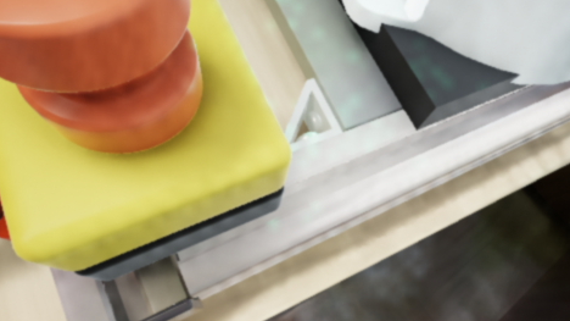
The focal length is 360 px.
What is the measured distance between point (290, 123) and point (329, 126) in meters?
0.019

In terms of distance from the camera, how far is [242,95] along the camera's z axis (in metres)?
0.102

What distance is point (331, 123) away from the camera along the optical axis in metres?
0.169

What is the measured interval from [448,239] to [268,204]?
1083mm

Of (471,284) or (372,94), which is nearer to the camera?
(372,94)

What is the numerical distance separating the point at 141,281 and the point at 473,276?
111.7 centimetres

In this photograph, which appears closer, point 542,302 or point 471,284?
point 542,302

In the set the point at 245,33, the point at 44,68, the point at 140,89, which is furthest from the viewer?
the point at 245,33

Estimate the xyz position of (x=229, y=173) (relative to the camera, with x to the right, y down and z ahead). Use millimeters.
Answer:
(-14, 4, 93)

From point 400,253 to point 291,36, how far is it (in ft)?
3.173

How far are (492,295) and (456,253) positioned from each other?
15.7 centimetres

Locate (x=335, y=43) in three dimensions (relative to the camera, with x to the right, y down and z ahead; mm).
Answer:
(26, -58, 182)

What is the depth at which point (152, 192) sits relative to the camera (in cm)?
8.9

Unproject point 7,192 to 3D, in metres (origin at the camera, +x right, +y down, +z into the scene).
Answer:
(-0.061, 0.007, 0.087)

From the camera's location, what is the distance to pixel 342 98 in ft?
0.559

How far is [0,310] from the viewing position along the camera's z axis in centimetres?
15.9

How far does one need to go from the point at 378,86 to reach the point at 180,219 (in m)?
0.117

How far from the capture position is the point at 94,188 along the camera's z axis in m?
0.088

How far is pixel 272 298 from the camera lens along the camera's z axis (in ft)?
0.553

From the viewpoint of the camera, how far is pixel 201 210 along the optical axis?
10.2 cm

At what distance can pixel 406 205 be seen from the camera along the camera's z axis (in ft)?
0.632

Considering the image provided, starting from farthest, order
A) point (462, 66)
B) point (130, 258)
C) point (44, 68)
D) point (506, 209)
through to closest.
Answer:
1. point (506, 209)
2. point (462, 66)
3. point (130, 258)
4. point (44, 68)

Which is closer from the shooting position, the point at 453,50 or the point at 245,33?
the point at 453,50
